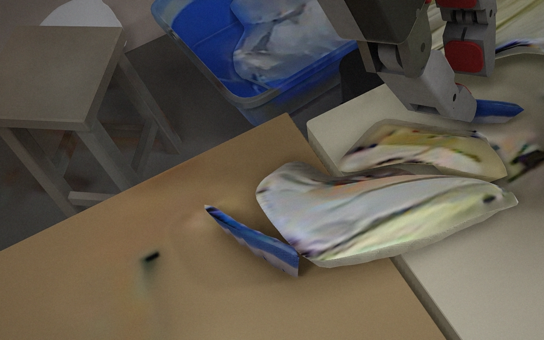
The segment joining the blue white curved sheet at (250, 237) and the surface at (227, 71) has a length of 125.3 centimetres.
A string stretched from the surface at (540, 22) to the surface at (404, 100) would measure 17.3 centimetres.
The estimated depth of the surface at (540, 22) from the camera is 48.1 centimetres.
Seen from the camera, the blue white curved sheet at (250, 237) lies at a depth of 42.1 centimetres.
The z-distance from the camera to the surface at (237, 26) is 173.1 centimetres.
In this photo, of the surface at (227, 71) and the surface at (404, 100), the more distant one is the surface at (227, 71).
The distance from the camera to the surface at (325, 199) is 43.7 centimetres.
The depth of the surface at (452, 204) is 39.4 centimetres.
